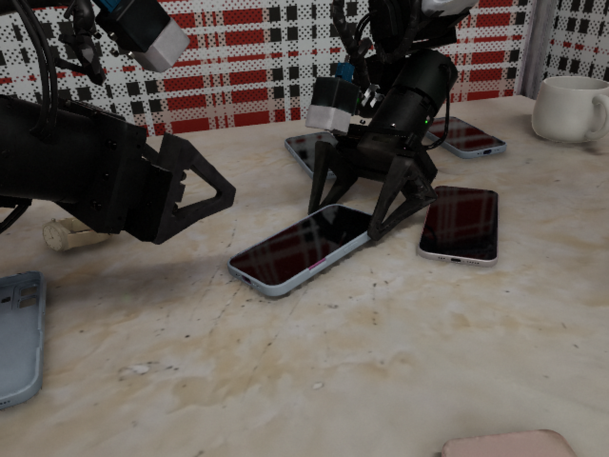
From the camera, how far is the beige wristwatch @ 56,232?
Answer:
Roughly 46.2 cm.
the camera and the black phone @ 460,217 more than 100 cm apart? Yes or no?
Answer:
No.
depth from camera for the point at 108,67
Answer:
I'd estimate 79.3 cm.
Quick one: depth of the blue phone case @ 470,153?
Answer:
Close to 64.4 cm.
Measure the straight-line distance from the blue phone case @ 470,153 to the white cup @ 570,109.
Answer:
Roughly 15.5 cm.
The point at 428,248 is how far from the camera?
Answer:
Estimated at 44.3 cm.
